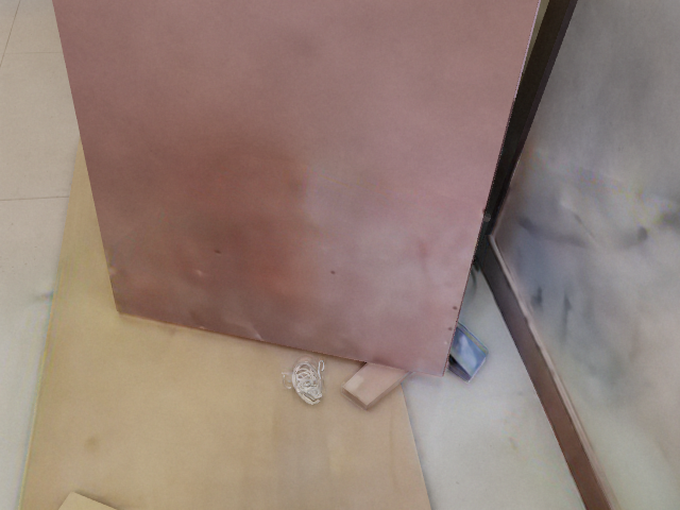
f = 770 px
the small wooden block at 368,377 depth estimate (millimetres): 1324
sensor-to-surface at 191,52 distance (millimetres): 990
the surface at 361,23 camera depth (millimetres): 915
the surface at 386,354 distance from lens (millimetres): 1320
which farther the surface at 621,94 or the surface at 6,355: surface at 6,355
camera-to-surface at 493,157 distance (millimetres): 1005
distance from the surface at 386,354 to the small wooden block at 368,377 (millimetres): 51
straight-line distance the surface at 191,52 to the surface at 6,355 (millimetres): 682
